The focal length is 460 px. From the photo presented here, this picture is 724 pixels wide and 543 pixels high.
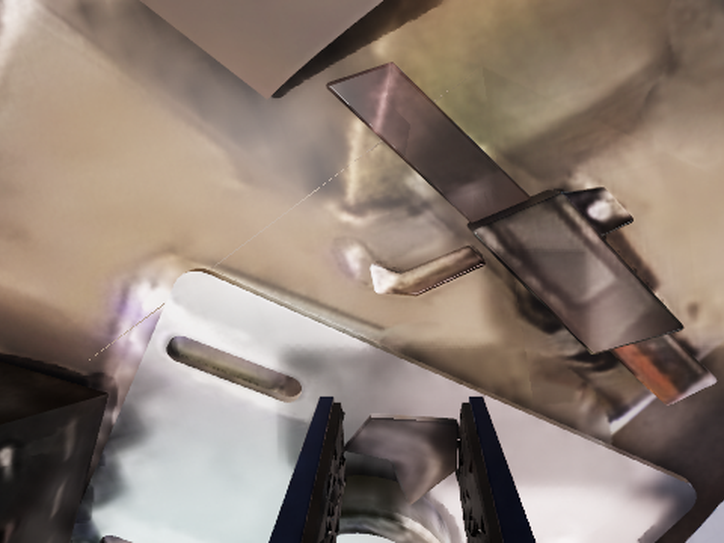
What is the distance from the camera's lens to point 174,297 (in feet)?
0.491

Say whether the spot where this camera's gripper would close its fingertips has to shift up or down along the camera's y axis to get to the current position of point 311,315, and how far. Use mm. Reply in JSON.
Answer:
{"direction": "up", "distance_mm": 31}

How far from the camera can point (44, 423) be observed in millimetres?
147

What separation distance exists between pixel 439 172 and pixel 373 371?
6.8 centimetres

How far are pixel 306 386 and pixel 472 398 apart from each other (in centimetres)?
6.1

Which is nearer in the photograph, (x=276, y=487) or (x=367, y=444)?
(x=367, y=444)

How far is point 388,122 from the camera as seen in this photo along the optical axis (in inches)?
5.10

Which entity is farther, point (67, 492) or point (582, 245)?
point (67, 492)

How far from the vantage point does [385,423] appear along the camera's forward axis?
119mm

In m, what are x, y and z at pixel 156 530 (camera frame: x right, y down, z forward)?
(-0.076, 0.096, 0.177)

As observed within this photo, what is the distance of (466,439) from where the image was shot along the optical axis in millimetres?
106

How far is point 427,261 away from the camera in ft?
0.465

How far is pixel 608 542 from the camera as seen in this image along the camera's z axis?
0.538ft

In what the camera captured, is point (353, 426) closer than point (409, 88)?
No

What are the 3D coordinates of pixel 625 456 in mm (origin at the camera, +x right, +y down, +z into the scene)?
(93, 65, 153)

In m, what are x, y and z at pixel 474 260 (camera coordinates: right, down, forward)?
(0.035, -0.004, 0.138)

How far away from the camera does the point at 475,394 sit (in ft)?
0.496

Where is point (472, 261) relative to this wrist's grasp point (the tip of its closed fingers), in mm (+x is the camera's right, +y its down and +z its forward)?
(23, -49, 15)

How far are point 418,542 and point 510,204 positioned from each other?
4.48 inches

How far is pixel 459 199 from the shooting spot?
13.4 centimetres

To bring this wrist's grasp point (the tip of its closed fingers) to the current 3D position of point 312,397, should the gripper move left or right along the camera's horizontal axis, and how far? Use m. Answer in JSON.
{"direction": "left", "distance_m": 0.027}

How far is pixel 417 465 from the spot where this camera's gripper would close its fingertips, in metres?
0.008

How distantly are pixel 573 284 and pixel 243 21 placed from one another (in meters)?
0.114

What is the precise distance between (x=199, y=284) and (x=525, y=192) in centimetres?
10.4

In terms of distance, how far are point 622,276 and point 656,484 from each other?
86 millimetres
